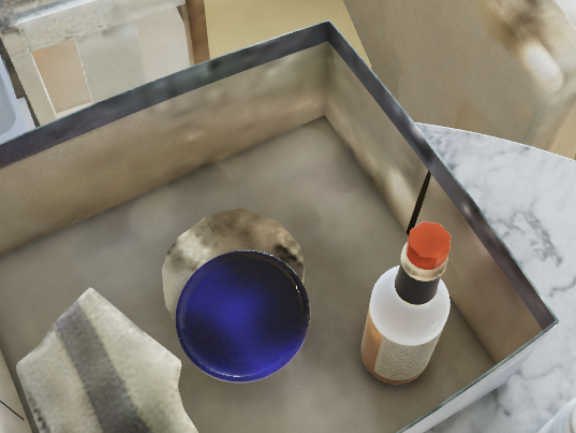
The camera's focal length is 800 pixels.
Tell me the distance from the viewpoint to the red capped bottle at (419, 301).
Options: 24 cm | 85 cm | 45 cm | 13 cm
45 cm
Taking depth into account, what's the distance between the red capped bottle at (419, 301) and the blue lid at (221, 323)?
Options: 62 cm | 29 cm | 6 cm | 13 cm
13 cm
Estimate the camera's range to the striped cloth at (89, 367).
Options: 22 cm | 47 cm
47 cm
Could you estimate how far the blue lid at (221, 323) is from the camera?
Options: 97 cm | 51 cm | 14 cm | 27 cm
51 cm
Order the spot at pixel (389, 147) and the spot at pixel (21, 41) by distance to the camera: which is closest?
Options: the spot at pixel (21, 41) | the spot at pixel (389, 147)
the spot at pixel (389, 147)
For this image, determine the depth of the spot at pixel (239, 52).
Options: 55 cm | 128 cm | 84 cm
55 cm
